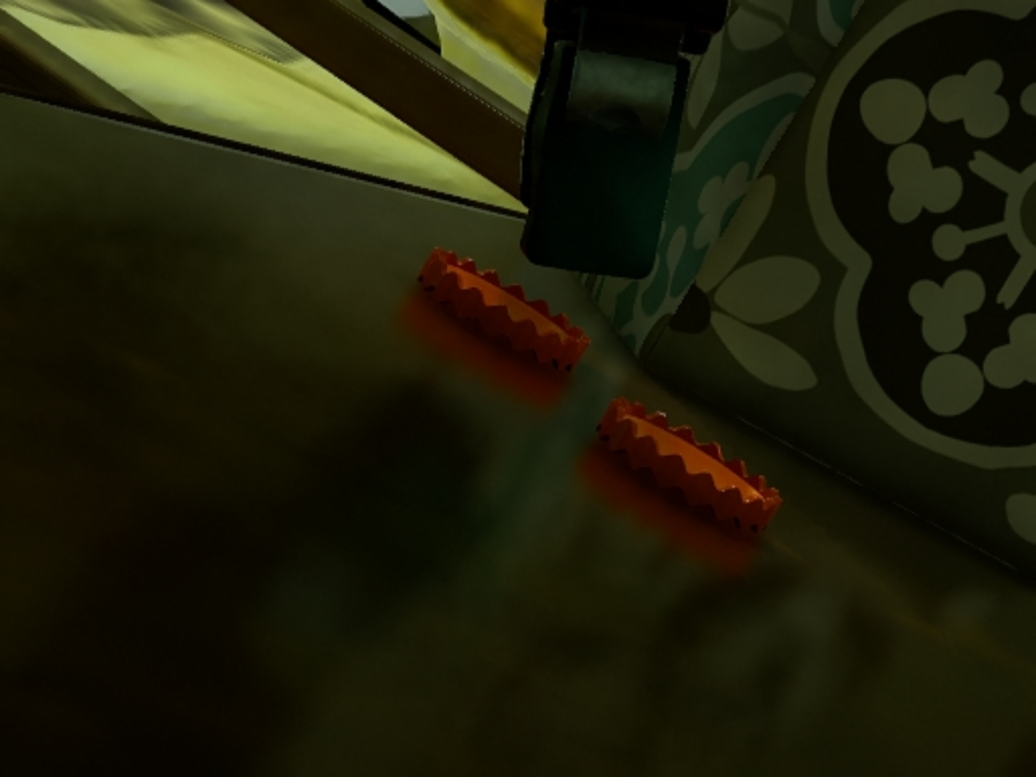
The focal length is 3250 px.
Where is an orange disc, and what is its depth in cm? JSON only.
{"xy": [498, 304], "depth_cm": 55.3}
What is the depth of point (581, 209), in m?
0.53
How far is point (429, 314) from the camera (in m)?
0.55
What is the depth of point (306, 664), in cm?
32.1
